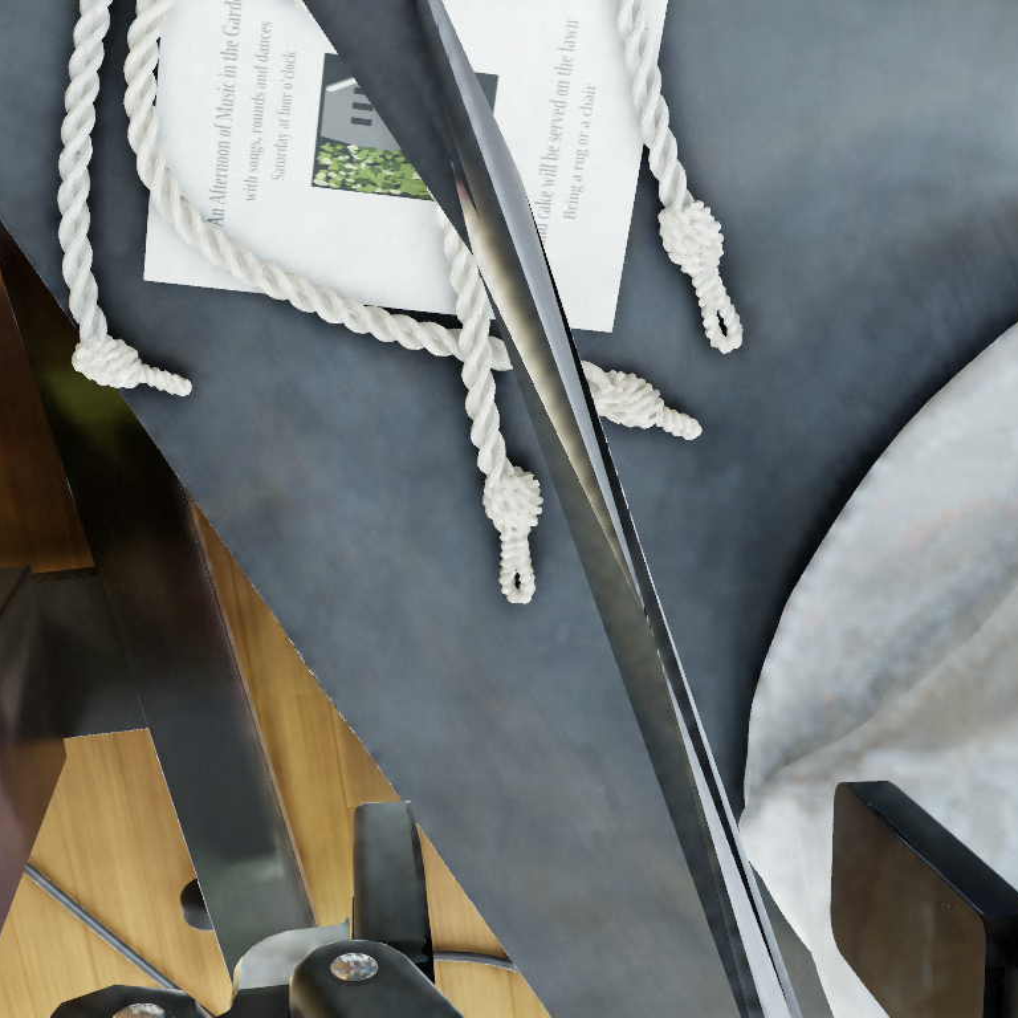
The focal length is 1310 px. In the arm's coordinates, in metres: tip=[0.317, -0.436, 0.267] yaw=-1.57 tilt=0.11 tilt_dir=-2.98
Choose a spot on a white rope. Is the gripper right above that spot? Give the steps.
White rope: pixel (508, 510)
Spot straight below the gripper: (409, 362)
Gap right in the image ~ 0.036 m
Gap up in the image ~ -0.055 m
Image right, in the arm's axes = (cos(yaw), sin(yaw)) = (cos(-1.57), sin(-1.57)) = (0.001, -1.000)
Image up, in the arm's axes = (-sin(yaw), cos(yaw)) = (1.000, 0.001)
Move = gap right * image right + gap up * image up = 0.036 * (0.001, -1.000) + (-0.055) * (1.000, 0.001) = (-0.055, -0.036) m
New position = tip + move = (0.317, -0.436) + (-0.055, -0.036) = (0.262, -0.472) m
Distance to move = sqrt((-0.055)**2 + (-0.036)**2) = 0.066 m
Lined up (within 0.02 m)? 0.066 >= 0.02, so no
